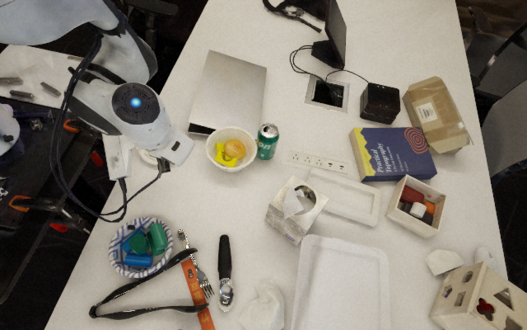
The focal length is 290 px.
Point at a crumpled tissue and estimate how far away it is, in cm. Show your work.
Pixel: (258, 310)
Endpoints: (246, 304), (284, 304)
Size in pixels = 284 - 246 = 38 px
Actual size ≈ 9.3 cm
Distance = focal length * actual size / size in pixels = 290 * 9.3 / 38 = 71.0 cm
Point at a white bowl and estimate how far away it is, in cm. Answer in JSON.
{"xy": [224, 135], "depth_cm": 92.0}
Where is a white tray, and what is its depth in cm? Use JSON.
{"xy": [348, 205], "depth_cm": 86.9}
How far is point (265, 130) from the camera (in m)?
0.895
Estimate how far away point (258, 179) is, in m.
0.895
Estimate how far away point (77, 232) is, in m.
1.485
